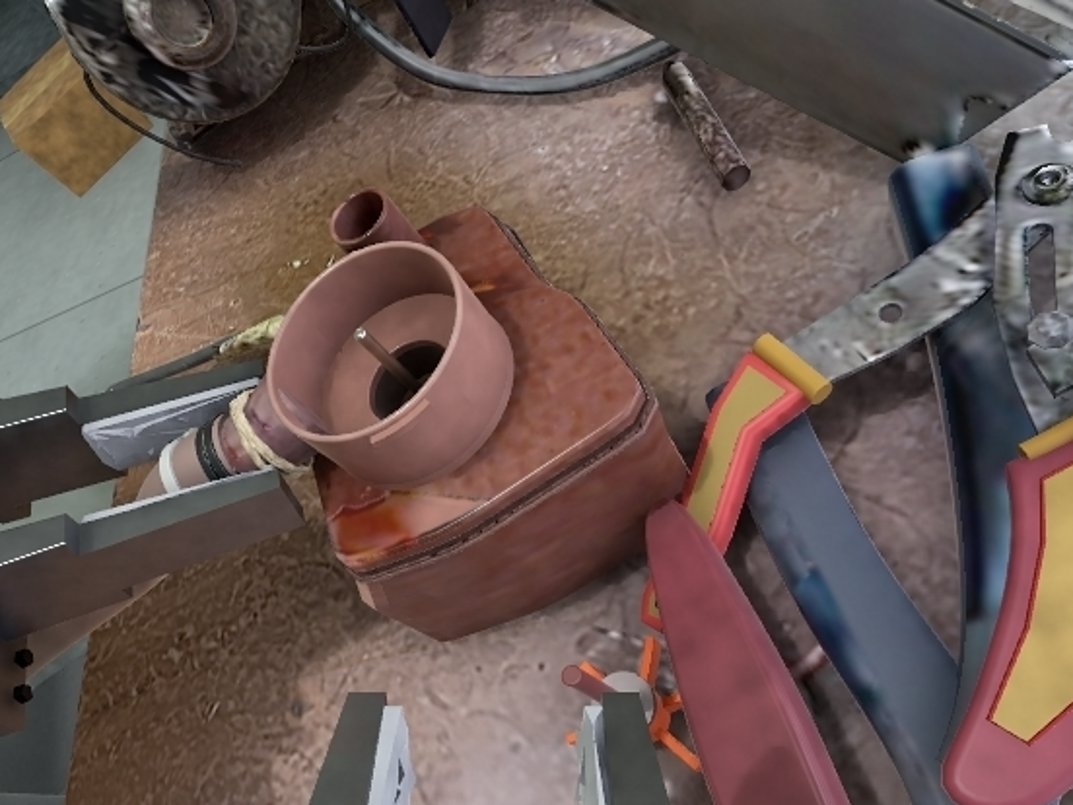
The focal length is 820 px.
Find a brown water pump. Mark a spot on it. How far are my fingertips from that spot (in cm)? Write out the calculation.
Where the fingertips would meet: at (494, 748), depth ≈ 9.8 cm
Brown water pump: at (451, 500), depth ≈ 15.9 cm
Forward = object depth − fingertip depth = 15.9 − 9.8 = 6.1 cm
Right of the fingertips ≈ -1.0 cm
Down from the fingertips ≈ -3.1 cm
Straight-line distance = √(forward² + right² + down²) = √(6.1² + (-1.0)² + (-3.1)²) = 6.9 cm
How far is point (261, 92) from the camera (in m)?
0.302
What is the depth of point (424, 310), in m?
0.173
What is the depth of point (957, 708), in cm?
14.2
